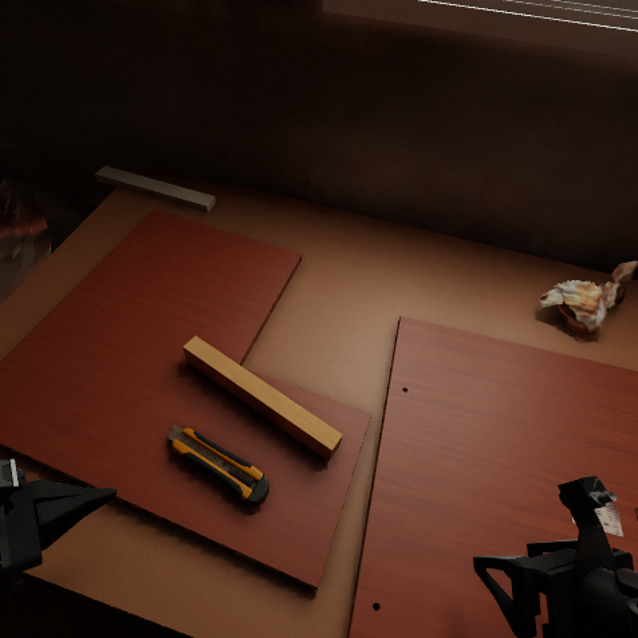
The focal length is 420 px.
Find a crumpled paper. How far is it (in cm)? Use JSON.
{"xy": [571, 299], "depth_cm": 71.0}
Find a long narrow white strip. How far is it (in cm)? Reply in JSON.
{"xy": [196, 201], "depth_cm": 87.9}
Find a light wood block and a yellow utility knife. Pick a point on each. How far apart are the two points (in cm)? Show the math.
Light wood block: pixel (311, 434), depth ≈ 53.4 cm
Yellow utility knife: pixel (233, 467), depth ≈ 52.3 cm
Gap across the image ≈ 10.6 cm
Depth gap = 53.4 - 52.3 = 1.1 cm
Total distance = sqrt(gap across the image^2 + depth gap^2) = sqrt(10.6^2 + 1.1^2) = 10.7 cm
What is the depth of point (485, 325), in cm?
73.3
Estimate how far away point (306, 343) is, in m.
0.691
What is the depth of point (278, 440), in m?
0.569
